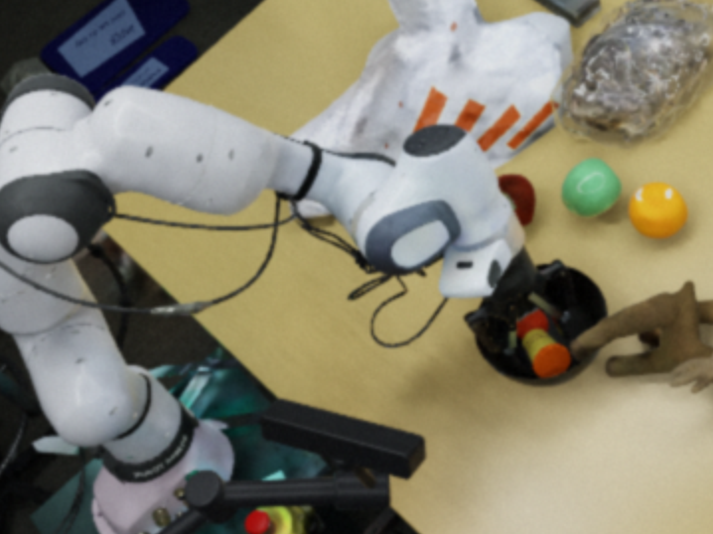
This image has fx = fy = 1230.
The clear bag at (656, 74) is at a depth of 1.67 m.
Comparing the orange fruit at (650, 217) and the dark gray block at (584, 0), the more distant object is the dark gray block.
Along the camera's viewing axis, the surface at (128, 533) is 1.70 m out.
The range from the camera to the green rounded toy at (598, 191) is 1.63 m.
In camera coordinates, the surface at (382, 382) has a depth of 1.66 m.
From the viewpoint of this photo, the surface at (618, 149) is 1.74 m away.
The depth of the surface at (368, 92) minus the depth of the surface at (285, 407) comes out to 0.59 m.
